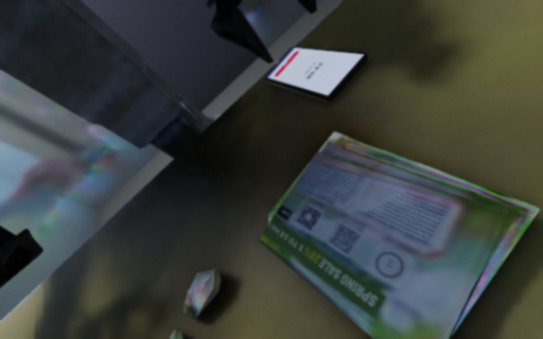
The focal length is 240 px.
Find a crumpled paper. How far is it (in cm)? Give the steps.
Pixel: (194, 295)
Edges: (185, 312), (218, 268)
Apparent span = √((218 - 185)² + (312 - 268)²) = 55 px
Real span ≈ 5.6 cm
Distance = focal length × real span / apparent span = 240 × 5.6 / 55 = 24.4 cm
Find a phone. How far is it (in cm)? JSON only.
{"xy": [318, 78], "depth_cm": 31.4}
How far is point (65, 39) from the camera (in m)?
0.471
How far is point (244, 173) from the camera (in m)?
0.314
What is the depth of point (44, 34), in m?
0.455
